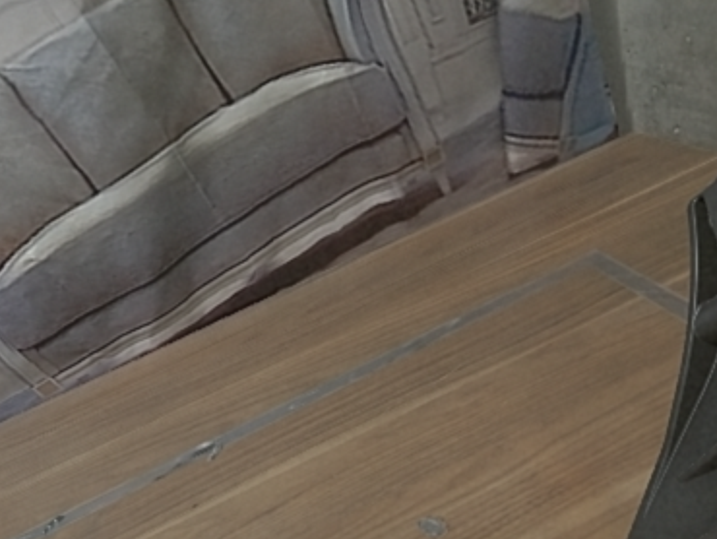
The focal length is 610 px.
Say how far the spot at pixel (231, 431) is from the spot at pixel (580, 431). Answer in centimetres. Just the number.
33.0
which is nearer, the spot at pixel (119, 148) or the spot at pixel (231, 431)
spot at pixel (231, 431)
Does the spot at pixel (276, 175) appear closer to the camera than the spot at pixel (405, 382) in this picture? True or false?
false
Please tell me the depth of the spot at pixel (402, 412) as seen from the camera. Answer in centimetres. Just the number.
52.0
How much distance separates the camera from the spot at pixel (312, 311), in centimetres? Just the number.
74.7
